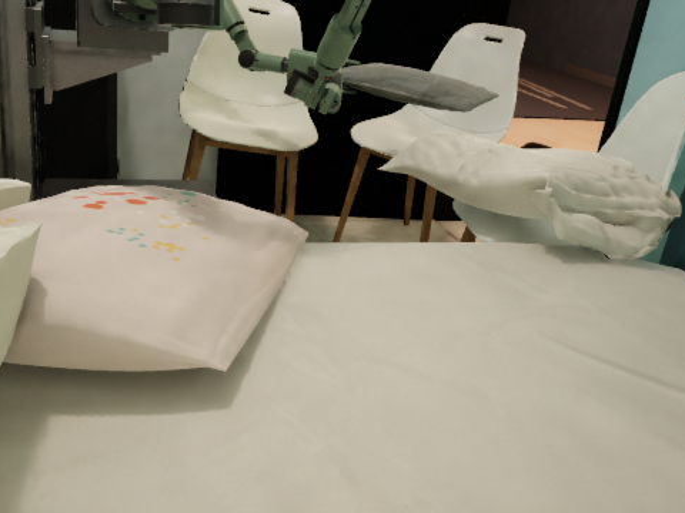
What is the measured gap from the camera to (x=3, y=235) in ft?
2.462

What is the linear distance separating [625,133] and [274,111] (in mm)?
1176

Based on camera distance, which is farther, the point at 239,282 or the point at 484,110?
the point at 484,110

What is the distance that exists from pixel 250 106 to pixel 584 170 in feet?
4.418

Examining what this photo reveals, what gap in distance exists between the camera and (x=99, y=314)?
2.703ft

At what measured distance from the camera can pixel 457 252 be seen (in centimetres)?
141.5

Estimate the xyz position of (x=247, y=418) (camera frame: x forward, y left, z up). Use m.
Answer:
(0.852, 0.110, -0.188)

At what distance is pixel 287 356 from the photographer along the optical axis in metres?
0.988

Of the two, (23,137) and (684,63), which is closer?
(23,137)

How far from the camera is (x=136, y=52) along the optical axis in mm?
1429

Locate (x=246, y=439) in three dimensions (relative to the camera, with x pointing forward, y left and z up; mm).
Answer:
(816, 107, -204)

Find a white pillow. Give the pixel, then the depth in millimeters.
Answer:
[600, 190], 1533 millimeters

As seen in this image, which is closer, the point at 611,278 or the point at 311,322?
the point at 311,322

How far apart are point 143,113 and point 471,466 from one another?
210.2 centimetres

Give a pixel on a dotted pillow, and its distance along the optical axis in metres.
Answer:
[210, 281], 0.976 metres

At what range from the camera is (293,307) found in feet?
3.689

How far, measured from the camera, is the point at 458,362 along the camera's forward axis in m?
1.032

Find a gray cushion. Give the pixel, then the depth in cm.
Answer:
(460,94), 182.9 cm

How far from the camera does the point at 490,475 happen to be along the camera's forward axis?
2.671ft

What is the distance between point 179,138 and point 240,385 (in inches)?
75.51
